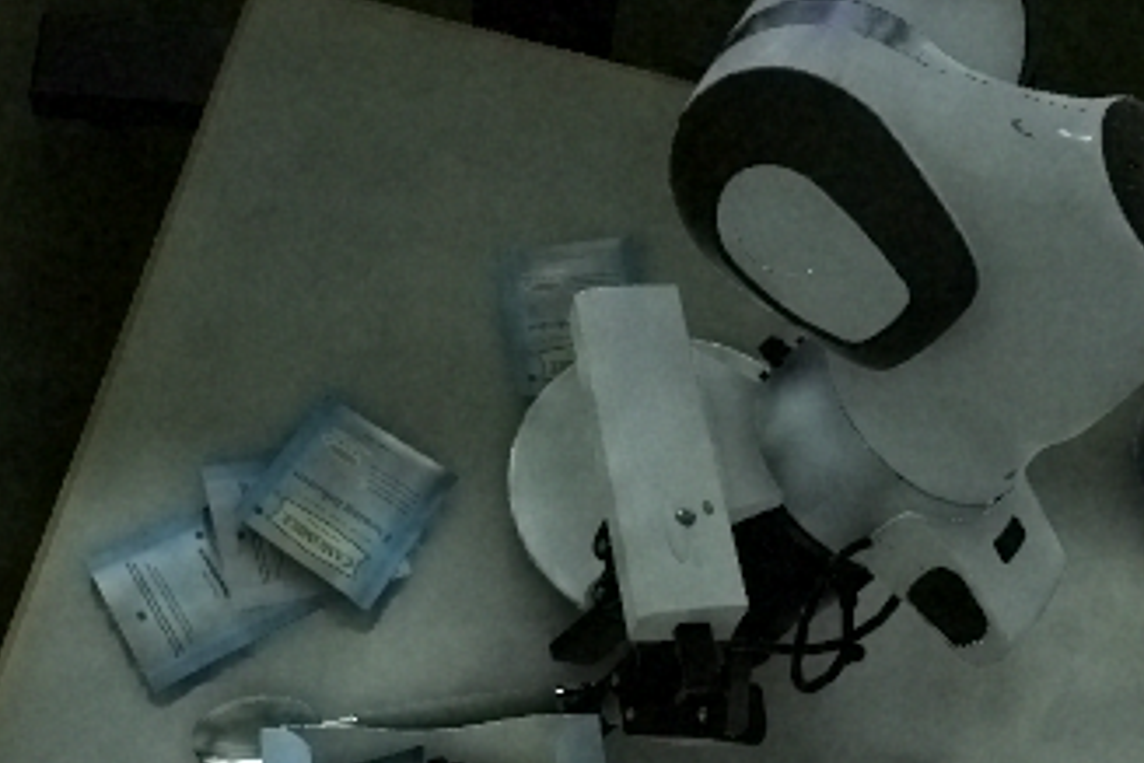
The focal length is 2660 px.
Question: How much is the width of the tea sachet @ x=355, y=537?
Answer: ~6.7 centimetres

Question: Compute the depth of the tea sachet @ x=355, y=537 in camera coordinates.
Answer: ~111.7 centimetres

